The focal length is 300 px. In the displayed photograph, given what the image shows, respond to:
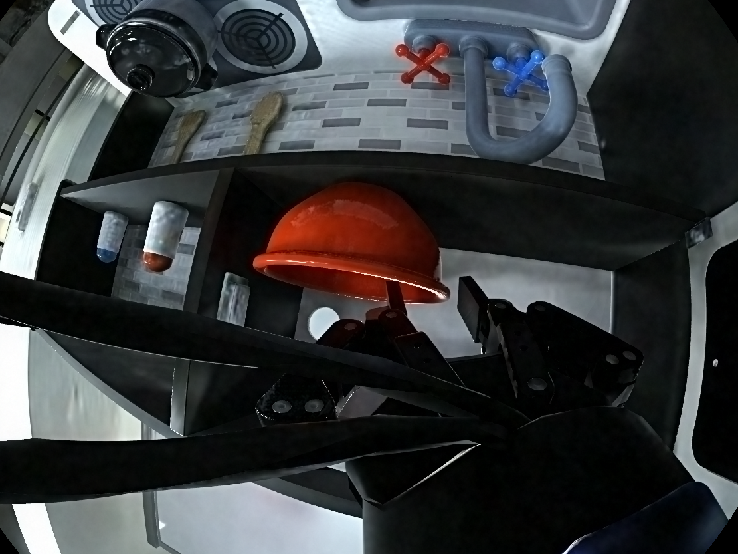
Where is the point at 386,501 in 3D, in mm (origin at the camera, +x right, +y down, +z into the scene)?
(4, 47, 51)

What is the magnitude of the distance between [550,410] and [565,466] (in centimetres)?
4.6

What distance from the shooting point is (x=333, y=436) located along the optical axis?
2.4 cm

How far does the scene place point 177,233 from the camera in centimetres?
22.6

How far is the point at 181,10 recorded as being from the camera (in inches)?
6.73

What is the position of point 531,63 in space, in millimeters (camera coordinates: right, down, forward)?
(134, -174, 182)

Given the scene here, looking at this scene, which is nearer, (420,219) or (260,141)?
(420,219)

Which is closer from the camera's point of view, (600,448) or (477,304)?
(600,448)

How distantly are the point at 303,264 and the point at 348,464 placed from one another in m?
0.08

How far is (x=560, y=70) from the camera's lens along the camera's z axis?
0.13m

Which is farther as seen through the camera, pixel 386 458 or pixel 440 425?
pixel 386 458

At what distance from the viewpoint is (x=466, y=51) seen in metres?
0.21

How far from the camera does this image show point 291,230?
0.433 ft

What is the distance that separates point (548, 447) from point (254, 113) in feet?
1.27

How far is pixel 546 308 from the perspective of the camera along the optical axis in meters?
0.12

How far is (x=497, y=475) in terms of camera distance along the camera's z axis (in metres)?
0.04

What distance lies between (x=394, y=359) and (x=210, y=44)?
346 mm

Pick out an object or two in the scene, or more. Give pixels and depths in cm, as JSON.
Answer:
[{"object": "red-orange bowl", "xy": [341, 236], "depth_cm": 12.3}, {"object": "blue tap handle", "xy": [524, 68], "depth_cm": 19.1}, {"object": "faucet", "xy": [504, 151], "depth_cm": 16.4}, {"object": "white shaker", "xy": [165, 214], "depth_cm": 21.5}, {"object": "grey pot", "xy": [168, 8], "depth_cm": 16.1}, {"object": "black pot lid", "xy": [155, 51], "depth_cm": 17.9}]
